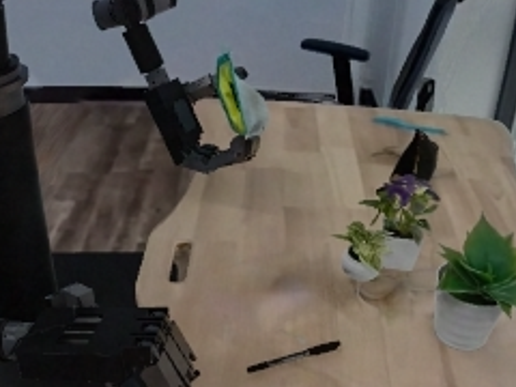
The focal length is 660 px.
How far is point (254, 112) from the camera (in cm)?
118.6
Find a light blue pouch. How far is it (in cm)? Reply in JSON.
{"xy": [246, 119], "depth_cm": 113.4}
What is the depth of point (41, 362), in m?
0.648
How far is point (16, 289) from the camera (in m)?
1.272
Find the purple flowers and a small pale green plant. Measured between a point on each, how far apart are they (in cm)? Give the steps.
Purple flowers: pixel (403, 252), depth ≈ 105.8 cm
Small pale green plant: pixel (364, 265), depth ≈ 102.4 cm
Difference in the image plane ≈ 7.0 cm
Depth difference = 105.8 - 102.4 = 3.4 cm
Total distance = sqrt(difference in the image plane^2 + depth difference^2) = sqrt(7.0^2 + 3.4^2) = 7.8 cm
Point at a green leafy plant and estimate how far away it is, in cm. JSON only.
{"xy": [467, 282], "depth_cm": 89.3}
